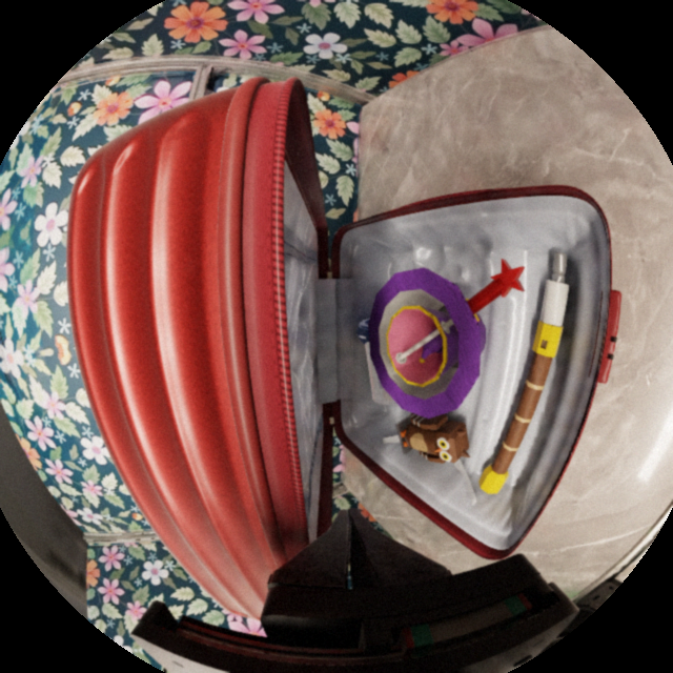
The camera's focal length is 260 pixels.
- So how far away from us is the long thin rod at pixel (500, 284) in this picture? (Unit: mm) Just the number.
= 190
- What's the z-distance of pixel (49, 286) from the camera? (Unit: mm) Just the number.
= 274
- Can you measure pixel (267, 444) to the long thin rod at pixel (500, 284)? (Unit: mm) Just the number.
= 214
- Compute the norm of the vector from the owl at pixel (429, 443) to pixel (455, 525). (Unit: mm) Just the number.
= 133
